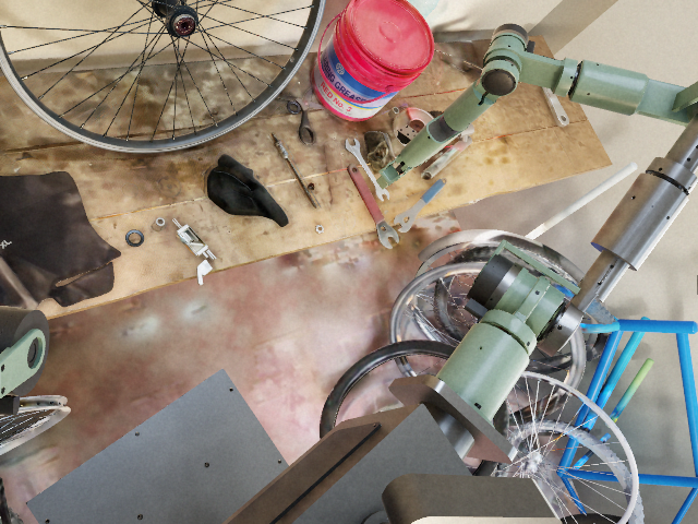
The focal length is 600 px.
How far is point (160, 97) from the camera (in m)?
1.131
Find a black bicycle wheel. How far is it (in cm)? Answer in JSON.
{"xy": [184, 25], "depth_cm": 90.5}
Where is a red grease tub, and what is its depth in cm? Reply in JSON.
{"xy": [341, 71], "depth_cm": 119.1}
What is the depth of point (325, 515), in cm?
60.3
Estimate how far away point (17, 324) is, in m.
0.432
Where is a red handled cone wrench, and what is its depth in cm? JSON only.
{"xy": [371, 201], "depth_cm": 125.6}
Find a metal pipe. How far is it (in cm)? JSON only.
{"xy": [429, 173], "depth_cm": 135.8}
